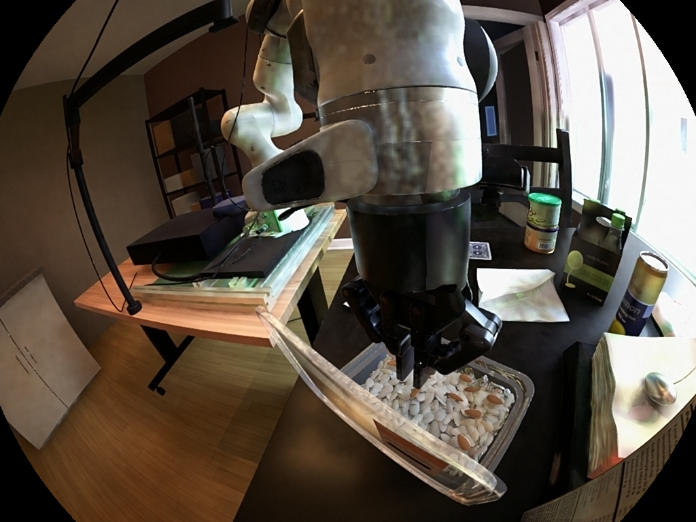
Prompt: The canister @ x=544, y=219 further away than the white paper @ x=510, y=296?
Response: Yes

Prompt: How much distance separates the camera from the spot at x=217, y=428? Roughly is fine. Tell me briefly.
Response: Roughly 93 centimetres.

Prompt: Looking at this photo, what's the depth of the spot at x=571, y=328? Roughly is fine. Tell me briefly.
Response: Roughly 30 centimetres.

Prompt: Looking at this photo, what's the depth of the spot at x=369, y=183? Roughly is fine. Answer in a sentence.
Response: Its depth is about 11 centimetres.

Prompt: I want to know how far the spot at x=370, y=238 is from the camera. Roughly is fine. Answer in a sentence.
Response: The spot at x=370, y=238 sits about 13 centimetres away.

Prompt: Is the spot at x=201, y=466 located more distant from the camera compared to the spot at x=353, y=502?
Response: Yes

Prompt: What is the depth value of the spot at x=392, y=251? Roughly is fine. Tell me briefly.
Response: Roughly 13 centimetres from the viewpoint.

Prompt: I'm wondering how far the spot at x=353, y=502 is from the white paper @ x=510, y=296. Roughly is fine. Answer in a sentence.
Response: That's roughly 38 centimetres.

